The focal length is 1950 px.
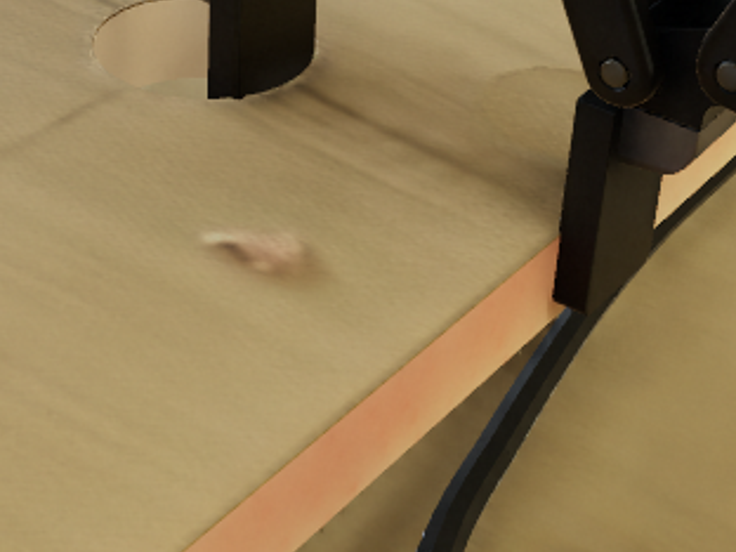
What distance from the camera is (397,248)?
11.47 inches

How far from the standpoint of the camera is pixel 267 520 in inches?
9.92

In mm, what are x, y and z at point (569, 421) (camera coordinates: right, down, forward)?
(37, 27, 361)

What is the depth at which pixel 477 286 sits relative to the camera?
28.4cm

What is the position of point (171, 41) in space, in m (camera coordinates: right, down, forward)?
(-0.035, -0.043, 0.359)

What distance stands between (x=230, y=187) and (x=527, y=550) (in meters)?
0.083

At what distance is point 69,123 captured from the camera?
0.316 meters

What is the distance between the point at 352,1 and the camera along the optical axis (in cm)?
35.6

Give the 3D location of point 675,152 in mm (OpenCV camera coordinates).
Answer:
(45, -18, 281)

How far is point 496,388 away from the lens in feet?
1.211

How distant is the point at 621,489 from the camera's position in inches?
13.60

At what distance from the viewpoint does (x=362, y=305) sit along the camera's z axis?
0.279 meters

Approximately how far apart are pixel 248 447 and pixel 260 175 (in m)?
0.065

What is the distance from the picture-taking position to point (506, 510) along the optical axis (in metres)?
0.340
